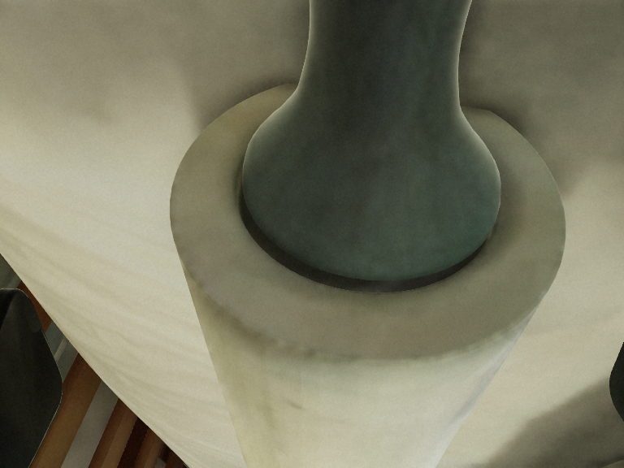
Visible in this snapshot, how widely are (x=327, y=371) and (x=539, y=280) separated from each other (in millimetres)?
32

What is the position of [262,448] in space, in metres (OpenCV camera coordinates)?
(-0.010, 0.045, 0.110)

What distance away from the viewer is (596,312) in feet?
0.455

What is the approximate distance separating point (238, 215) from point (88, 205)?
98 mm

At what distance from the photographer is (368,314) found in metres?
0.070

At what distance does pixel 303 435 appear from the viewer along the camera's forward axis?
90mm

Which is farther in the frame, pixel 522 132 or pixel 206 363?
pixel 206 363

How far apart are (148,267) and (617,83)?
0.480 feet

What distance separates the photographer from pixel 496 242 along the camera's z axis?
0.077m

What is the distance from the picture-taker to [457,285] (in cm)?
7.3

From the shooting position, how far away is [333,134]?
0.067 meters

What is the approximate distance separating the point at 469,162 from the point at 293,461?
68mm

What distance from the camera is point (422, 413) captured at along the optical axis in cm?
8.1

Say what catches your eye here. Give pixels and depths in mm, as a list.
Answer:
- cream cylinder (313,299): 71 mm

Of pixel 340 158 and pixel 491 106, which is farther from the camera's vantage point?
pixel 491 106

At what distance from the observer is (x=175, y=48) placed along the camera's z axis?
0.102 metres

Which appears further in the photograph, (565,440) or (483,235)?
(565,440)

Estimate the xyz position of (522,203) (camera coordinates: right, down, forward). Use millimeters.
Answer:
(32, -5, 82)
